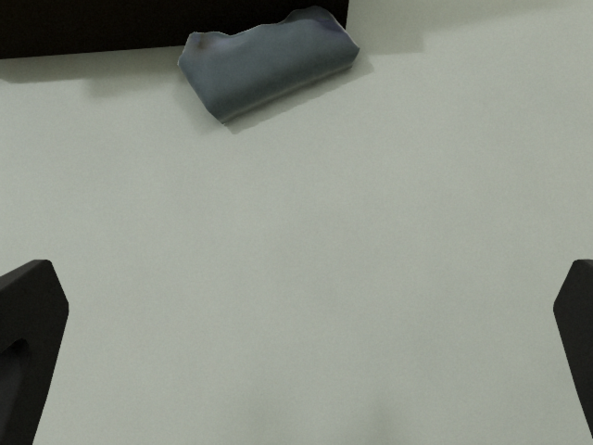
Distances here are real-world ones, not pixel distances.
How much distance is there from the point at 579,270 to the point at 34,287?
10.0 cm

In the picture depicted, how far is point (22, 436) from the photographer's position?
0.08 metres

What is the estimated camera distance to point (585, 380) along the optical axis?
8.8cm

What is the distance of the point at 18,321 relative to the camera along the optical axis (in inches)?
3.16

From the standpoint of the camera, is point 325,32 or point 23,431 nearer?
point 23,431

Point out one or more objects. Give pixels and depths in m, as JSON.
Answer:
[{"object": "blue-grey jagged slab", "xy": [283, 51], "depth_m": 0.578}]

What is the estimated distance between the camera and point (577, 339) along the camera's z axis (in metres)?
0.09

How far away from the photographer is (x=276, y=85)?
595 millimetres

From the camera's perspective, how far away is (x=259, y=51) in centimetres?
57.6

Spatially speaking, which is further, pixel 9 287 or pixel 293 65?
pixel 293 65

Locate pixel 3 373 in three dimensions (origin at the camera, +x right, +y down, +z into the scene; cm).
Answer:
(-5.1, 2.6, 8.3)

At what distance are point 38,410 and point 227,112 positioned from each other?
537 millimetres

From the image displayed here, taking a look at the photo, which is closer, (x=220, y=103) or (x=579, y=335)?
(x=579, y=335)

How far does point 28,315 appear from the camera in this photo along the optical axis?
8.4 centimetres

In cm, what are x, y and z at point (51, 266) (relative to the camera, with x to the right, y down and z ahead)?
(-4.7, 0.8, 9.1)

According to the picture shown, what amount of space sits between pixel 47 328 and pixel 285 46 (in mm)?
542

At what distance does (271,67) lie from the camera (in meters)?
0.58

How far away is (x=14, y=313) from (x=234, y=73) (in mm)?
528
